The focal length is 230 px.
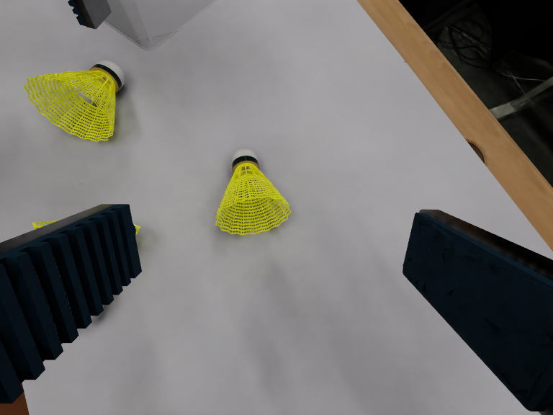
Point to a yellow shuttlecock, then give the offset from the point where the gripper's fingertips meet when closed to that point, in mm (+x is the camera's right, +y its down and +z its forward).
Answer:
[239,160], offset (-33, -55, 139)

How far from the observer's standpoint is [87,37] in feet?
0.86

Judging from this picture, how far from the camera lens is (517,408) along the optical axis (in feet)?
0.68

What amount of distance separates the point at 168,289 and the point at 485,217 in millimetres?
344

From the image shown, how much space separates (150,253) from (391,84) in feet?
1.14

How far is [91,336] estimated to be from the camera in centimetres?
18.4

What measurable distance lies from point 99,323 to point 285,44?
36.3 centimetres

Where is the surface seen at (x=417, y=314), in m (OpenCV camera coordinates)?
(0.137, 0.103, 0.218)

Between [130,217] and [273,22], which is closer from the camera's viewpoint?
[130,217]

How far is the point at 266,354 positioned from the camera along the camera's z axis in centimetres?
19.4

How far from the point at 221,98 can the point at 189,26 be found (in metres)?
0.11

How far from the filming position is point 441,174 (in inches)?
10.50

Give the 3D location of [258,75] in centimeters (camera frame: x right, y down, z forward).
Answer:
(-2.2, -16.2, 27.7)

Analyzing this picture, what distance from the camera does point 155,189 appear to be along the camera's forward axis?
0.22 m

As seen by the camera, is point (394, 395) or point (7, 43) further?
point (7, 43)

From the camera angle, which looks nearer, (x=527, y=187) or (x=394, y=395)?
(x=394, y=395)

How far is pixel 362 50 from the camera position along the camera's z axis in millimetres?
308

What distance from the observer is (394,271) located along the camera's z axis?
22.7 centimetres
